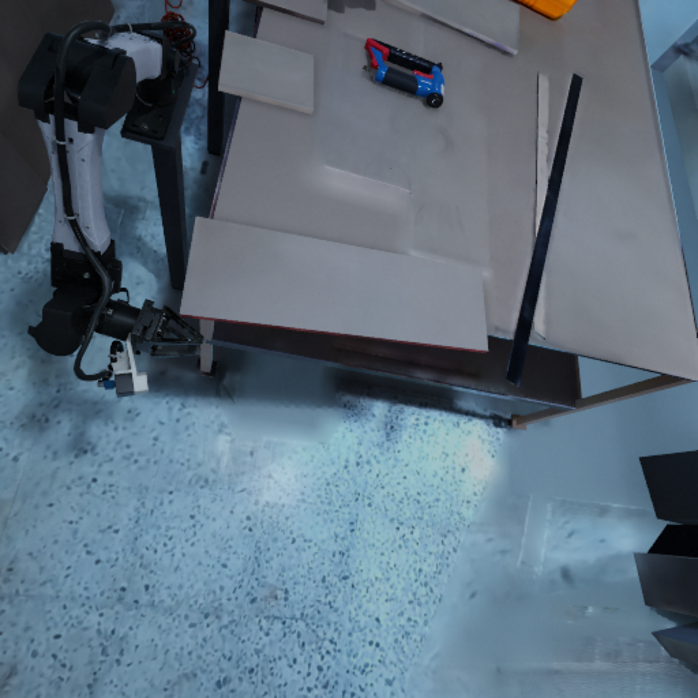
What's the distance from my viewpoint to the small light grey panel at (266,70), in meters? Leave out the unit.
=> 1.005
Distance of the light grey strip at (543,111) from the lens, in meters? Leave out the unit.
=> 1.266
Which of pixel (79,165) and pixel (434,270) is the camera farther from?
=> pixel (434,270)
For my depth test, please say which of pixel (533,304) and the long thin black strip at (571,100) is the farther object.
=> long thin black strip at (571,100)
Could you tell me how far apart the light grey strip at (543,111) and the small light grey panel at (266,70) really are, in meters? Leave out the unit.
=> 0.771
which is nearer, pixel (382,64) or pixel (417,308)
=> pixel (417,308)
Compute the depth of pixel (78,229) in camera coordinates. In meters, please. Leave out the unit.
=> 0.603
